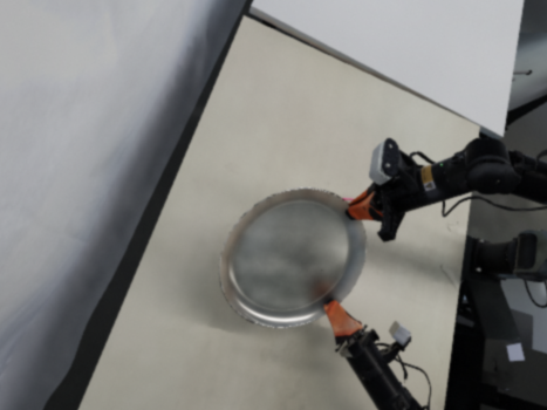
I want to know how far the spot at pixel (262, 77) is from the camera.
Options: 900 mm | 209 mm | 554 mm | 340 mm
900 mm

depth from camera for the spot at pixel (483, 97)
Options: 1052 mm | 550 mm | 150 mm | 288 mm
1052 mm

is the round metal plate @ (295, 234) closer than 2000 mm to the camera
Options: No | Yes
Yes

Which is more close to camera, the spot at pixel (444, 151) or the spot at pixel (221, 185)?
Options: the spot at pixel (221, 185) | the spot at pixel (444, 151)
the spot at pixel (221, 185)

